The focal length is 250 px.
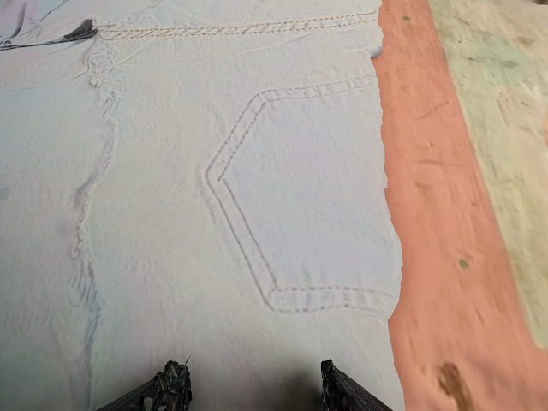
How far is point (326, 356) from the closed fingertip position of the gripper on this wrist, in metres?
0.03

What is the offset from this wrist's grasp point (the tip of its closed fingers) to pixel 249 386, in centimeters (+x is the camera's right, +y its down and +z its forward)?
(-0.2, 0.2, 0.3)

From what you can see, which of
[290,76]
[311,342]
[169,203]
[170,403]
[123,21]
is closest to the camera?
[170,403]

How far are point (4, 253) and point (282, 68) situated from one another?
0.15 metres

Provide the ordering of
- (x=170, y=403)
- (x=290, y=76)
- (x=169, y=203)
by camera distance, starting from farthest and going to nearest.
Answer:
(x=290, y=76) → (x=169, y=203) → (x=170, y=403)

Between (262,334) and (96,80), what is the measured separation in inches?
6.22

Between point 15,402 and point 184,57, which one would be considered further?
point 184,57

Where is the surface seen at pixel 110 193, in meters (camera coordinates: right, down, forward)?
(-0.072, -0.005, 0.108)

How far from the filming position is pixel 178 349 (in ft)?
0.28

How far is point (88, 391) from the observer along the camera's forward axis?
81 millimetres

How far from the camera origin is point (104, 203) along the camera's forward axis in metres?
0.11

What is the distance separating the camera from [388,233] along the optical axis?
3.91 inches

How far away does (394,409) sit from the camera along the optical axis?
0.08m

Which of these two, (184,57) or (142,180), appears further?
(184,57)

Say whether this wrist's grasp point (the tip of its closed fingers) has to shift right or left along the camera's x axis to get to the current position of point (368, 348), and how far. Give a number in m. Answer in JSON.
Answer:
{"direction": "right", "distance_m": 0.038}

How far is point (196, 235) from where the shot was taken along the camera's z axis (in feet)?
0.33

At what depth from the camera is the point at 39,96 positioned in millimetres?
134

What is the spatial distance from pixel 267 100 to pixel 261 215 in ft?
0.21

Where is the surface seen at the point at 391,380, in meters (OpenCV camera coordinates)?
(0.038, 0.057, 0.080)

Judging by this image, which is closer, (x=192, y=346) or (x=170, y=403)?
(x=170, y=403)

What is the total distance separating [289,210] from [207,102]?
75mm

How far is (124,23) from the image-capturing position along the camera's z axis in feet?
0.51

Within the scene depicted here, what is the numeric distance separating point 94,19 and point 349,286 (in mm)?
220

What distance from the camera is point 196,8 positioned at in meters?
0.16

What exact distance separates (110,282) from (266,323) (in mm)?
62

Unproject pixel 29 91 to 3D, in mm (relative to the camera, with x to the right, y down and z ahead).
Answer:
(-136, -64, 136)

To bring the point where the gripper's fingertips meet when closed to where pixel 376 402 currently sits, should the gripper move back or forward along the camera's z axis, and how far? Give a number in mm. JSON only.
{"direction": "back", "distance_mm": 26}
